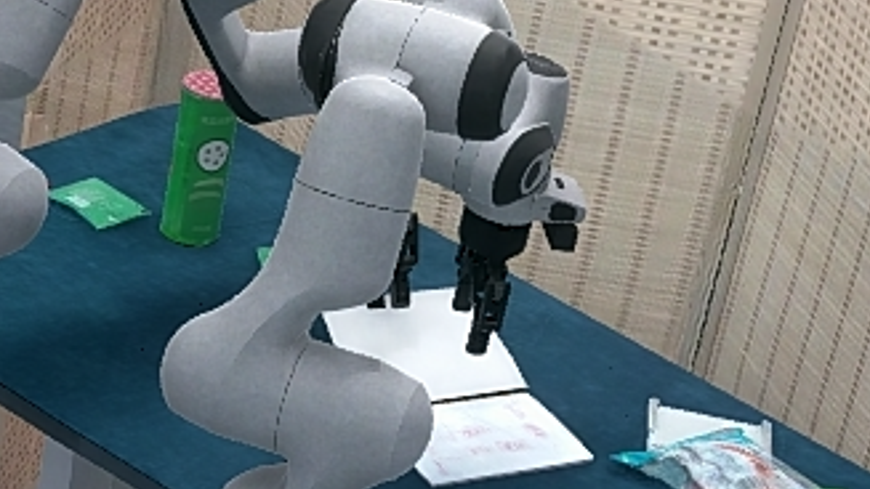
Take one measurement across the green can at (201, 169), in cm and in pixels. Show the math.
Real size ≈ 6.8 cm
Edge pixels: (170, 165), (228, 174)
Size in the image = sqrt((228 - 170)^2 + (174 - 165)^2) = 59 px
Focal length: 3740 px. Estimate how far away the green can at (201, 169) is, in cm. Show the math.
Distance from the camera = focal length * real size / size in the image = 3740 * 6.8 / 59 = 431.1 cm
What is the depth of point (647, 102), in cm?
467.1
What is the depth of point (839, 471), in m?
4.199
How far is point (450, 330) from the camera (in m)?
4.222
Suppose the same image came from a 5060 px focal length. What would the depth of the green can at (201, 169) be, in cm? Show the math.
Distance from the camera = focal length * real size / size in the image = 5060 * 6.8 / 59 = 583.2 cm
